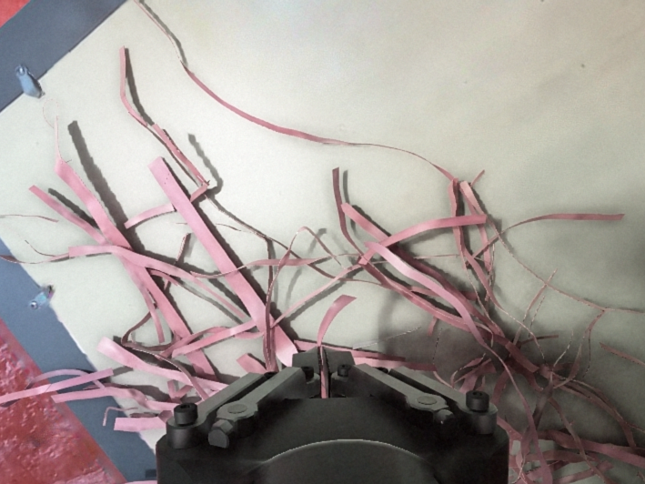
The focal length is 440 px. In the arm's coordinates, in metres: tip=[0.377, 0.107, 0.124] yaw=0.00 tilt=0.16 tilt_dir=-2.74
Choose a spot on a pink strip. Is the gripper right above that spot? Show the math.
Pink strip: at (463, 311)
Spot straight below the gripper: (330, 311)
Error right in the picture: about 0.079 m
Error up in the picture: about 0.016 m
Picture right, in the arm's axes = (cos(yaw), sin(yaw)) = (cos(0.00), sin(0.00)) = (1.000, 0.000)
Picture up, in the arm's axes = (-sin(yaw), cos(yaw)) = (0.000, 1.000)
Move = error right * picture right + error up * picture up = 0.079 * (1.000, 0.000) + 0.016 * (0.000, 1.000) = (0.079, 0.016) m
Target = tip + move = (0.377, 0.107) + (0.079, 0.016) = (0.456, 0.123) m
Distance to move = sqrt(0.079^2 + 0.016^2) = 0.081 m
Lined up (within 0.02 m)? 0.081 >= 0.02, so no
